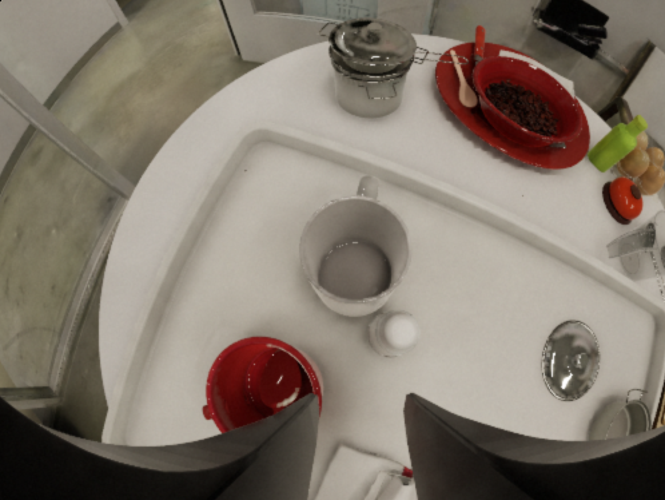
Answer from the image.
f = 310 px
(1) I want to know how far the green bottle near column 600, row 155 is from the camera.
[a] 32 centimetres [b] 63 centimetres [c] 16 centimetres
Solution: a
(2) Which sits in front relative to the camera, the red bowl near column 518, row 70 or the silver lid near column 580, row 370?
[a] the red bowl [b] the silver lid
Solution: b
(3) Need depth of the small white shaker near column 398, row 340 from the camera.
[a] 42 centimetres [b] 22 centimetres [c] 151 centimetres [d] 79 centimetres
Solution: b
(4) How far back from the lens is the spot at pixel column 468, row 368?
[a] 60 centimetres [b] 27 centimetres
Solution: b
